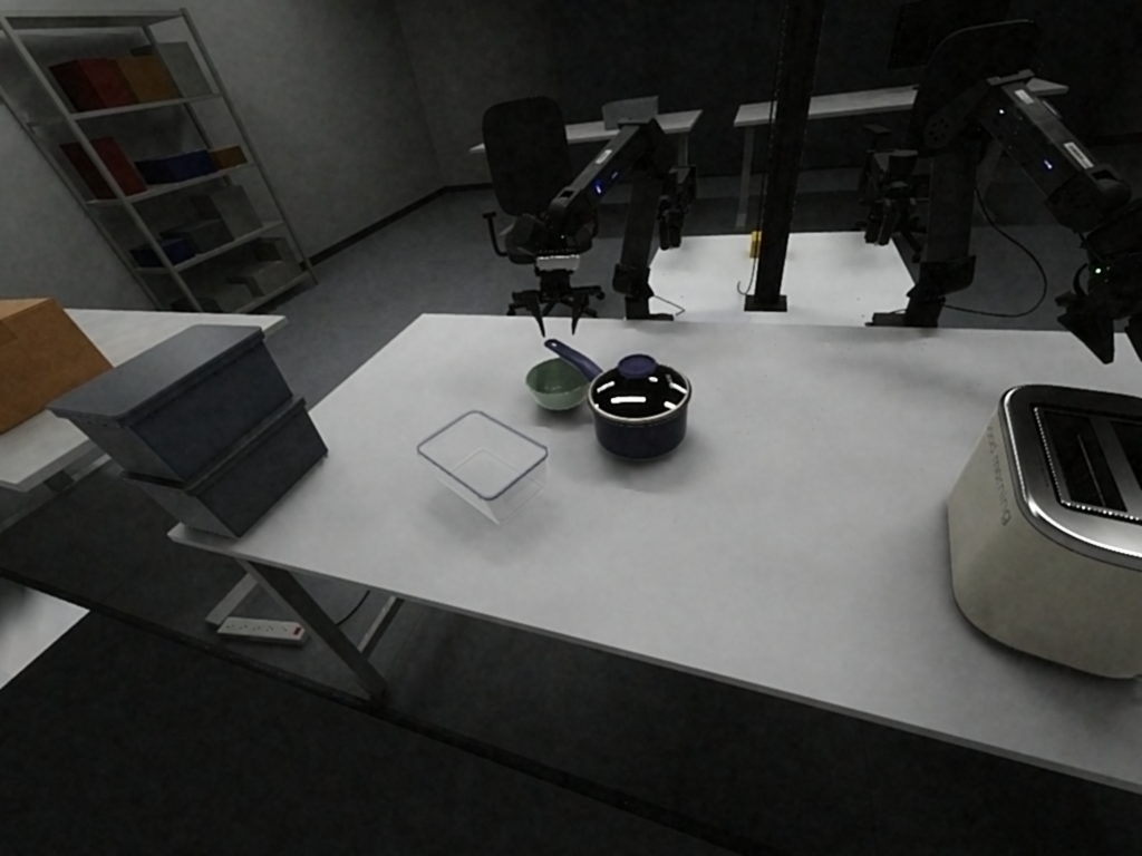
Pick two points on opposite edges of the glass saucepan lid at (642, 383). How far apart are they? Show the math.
Actual size ≈ 11.1 cm
Edges: (624, 421), (654, 360)
Apparent size = √((654 − 624)² + (421 − 360)²) = 68 px
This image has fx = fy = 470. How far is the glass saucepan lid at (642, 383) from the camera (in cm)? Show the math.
Distance from the camera = focal length × actual size / apparent size = 470 × 11.1 / 68 = 76.7 cm
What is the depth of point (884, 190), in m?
1.223
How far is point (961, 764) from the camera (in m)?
1.003
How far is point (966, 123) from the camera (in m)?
0.767
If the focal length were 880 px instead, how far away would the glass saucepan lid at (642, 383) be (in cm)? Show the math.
Distance from the camera = focal length × actual size / apparent size = 880 × 11.1 / 68 = 143.6 cm
